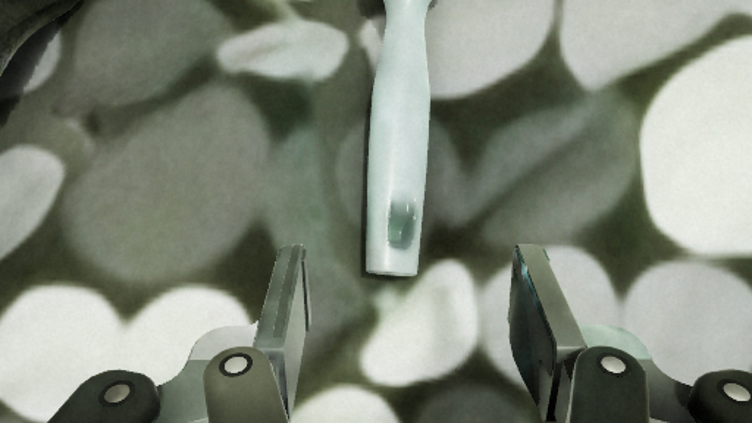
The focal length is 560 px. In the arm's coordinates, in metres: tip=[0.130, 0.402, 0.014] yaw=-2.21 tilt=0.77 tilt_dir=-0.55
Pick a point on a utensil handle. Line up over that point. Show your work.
Utensil handle: pixel (406, 90)
Where the gripper would land: (414, 298)
Offset right in the image ≈ -0.002 m
Offset up in the image ≈ 0.080 m
Image right, in the arm's axes = (cos(yaw), sin(yaw)) = (cos(-2.21), sin(-2.21)) = (-0.597, -0.803)
Image up, in the arm's axes = (-sin(yaw), cos(yaw)) = (0.803, -0.597)
Move = offset right × image right + offset up × image up = -0.002 × (-0.597, -0.803) + 0.080 × (0.803, -0.597) = (0.065, -0.046) m
Target = tip + move = (0.130, 0.402) + (0.065, -0.046) = (0.195, 0.356) m
Distance to move = √(0.065² + (-0.046)²) = 0.080 m
Lined up to begin with (within 0.02 m)? 0.080 ≥ 0.02, so no
